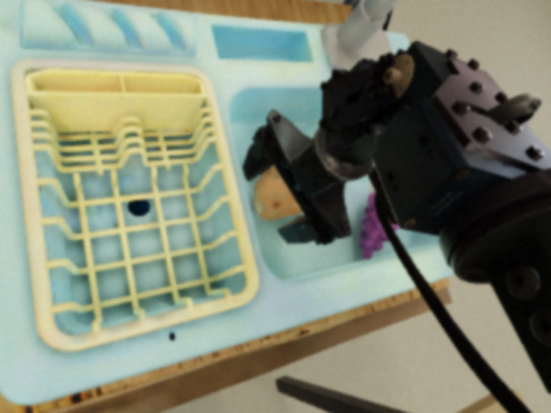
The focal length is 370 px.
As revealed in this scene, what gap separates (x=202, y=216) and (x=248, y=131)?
106 mm

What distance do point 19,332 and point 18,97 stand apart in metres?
0.136

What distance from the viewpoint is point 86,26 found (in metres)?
0.245

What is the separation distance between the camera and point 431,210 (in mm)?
107

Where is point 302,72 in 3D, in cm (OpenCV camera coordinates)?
(2.4, -12.0, 32.6)

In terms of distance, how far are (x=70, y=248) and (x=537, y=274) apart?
274 millimetres

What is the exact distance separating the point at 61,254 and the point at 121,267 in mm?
42

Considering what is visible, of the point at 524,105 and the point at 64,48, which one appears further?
the point at 64,48

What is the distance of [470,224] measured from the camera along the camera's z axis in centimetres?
10.2

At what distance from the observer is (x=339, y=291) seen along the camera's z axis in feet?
0.910

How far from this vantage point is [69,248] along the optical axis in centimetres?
26.3

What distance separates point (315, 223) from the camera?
0.260 m

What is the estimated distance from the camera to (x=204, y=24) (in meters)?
0.300

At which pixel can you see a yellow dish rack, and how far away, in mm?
(61, 84), 245 mm

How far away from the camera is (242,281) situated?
26.6 centimetres

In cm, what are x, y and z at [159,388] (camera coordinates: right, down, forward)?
(-9.4, 14.8, 29.7)

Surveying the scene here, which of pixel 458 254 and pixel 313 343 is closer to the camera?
pixel 458 254

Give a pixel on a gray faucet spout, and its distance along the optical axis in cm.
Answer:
[373, 5], 30.2 cm

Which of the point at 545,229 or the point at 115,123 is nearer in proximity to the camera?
the point at 545,229
